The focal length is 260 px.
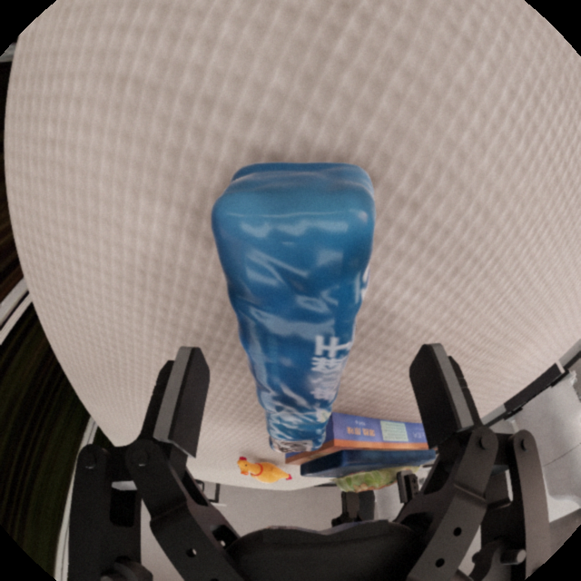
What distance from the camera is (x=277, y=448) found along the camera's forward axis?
0.183 meters

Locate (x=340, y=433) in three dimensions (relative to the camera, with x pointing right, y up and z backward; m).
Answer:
(0.048, -0.136, -0.216)

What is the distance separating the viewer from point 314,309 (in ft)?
0.263

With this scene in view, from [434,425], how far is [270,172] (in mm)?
104

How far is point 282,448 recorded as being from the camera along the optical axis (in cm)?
18.4

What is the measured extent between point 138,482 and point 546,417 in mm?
593

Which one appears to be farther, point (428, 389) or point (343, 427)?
point (343, 427)

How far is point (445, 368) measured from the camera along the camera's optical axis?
7.7 centimetres

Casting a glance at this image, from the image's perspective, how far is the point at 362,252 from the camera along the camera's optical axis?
68mm

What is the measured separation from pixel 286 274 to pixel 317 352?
0.037 m

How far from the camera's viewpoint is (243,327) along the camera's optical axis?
0.087m

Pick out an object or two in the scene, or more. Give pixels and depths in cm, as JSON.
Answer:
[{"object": "long blue snack package", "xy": [306, 336], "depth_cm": 8.8}, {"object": "green snack bag", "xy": [358, 485], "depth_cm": 22.7}, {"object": "orange rubber chicken", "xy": [265, 474], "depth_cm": 35.4}]

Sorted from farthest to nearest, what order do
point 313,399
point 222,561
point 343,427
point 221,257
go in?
point 343,427
point 313,399
point 221,257
point 222,561

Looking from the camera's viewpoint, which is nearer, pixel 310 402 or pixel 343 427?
pixel 310 402

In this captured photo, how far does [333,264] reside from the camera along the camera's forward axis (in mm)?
69

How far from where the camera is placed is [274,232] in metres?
0.064

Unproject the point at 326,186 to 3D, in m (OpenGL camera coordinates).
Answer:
(0.010, 0.030, -0.069)
